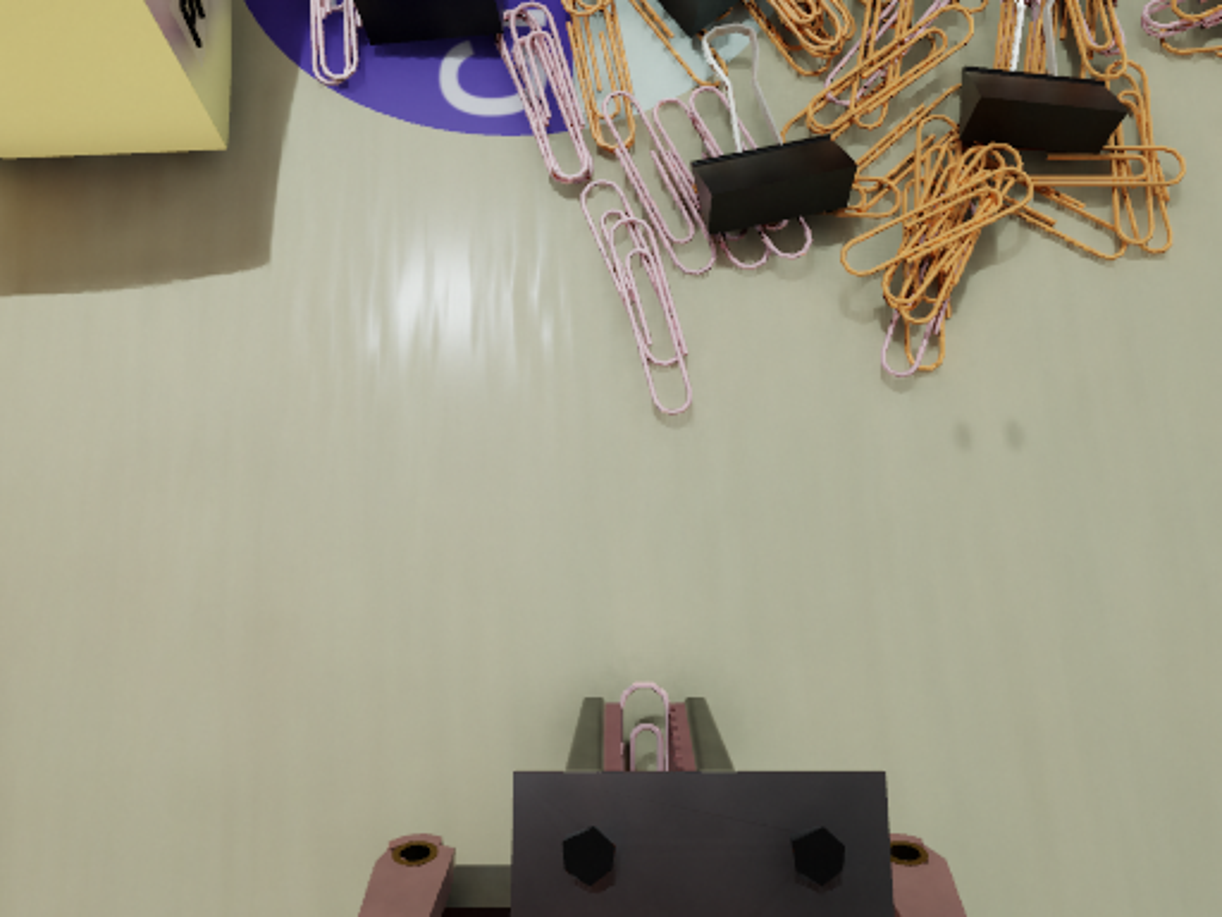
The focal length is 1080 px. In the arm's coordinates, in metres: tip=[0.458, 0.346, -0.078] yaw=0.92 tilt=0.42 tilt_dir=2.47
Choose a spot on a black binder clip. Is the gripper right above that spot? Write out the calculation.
Black binder clip: pixel (750, 187)
Spot straight below the gripper: (642, 752)
Gap right in the picture ≈ 0.023 m
Gap up in the picture ≈ 0.115 m
Picture right, in the arm's axes = (cos(yaw), sin(yaw)) = (cos(0.92), sin(0.92)) = (0.606, 0.796)
Picture up, in the arm's axes = (-sin(yaw), cos(yaw)) = (-0.796, 0.606)
Move = gap right × picture right + gap up × picture up = 0.023 × (0.606, 0.796) + 0.115 × (-0.796, 0.606) = (-0.078, 0.088) m
Goal = tip + move = (0.458, 0.346) + (-0.078, 0.088) = (0.380, 0.434) m
Distance to move = √((-0.078)² + 0.088²) = 0.118 m
Lined up (within 0.02 m)? 0.118 ≥ 0.02, so no
